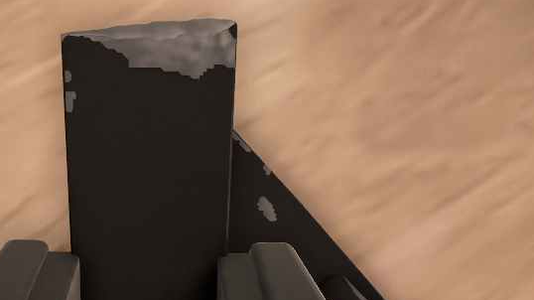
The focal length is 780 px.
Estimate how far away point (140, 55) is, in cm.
6.5
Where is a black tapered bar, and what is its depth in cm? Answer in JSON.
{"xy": [137, 190], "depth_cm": 6.9}
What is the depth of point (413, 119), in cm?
10.5
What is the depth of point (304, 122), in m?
0.10
